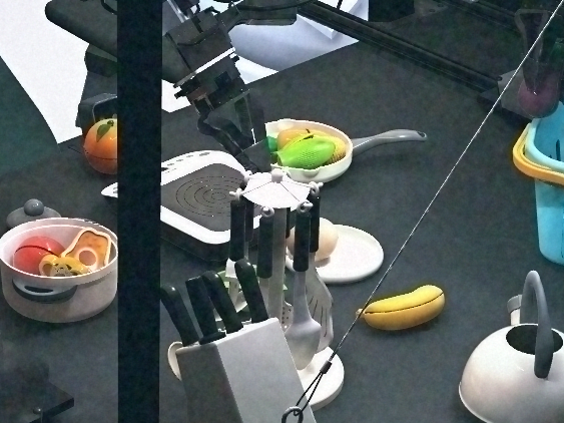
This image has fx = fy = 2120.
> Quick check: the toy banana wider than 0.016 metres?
Yep.
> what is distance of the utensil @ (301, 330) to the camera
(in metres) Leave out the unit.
1.90
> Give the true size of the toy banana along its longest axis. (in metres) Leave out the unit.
0.08
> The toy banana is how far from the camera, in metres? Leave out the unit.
2.03
